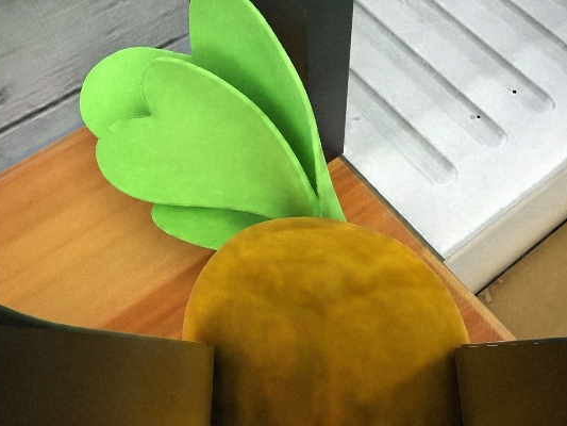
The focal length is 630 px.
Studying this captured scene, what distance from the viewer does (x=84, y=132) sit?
0.163 metres

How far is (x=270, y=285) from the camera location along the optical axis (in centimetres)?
7.4

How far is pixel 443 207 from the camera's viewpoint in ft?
0.499

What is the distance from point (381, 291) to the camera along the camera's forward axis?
0.246 feet

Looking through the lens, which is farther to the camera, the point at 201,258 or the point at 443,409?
the point at 201,258

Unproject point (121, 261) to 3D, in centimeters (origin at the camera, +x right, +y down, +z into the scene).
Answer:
(-3.7, 1.1, 14.5)

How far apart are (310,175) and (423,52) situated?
0.283ft

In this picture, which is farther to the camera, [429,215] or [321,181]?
[429,215]

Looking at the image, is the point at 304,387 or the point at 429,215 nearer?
the point at 304,387

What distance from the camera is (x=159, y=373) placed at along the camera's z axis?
49mm

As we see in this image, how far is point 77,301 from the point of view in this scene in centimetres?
14.1

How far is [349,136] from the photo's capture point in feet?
0.532

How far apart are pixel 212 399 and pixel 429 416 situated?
2.5 centimetres

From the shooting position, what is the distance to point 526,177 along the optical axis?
156 millimetres

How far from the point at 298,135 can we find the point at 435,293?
41 mm

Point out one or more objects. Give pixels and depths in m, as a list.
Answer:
- yellow toy vegetable [312,336]: 0.071 m

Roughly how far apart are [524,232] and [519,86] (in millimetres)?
66

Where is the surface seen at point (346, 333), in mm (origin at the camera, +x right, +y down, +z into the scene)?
(7, 14, 71)
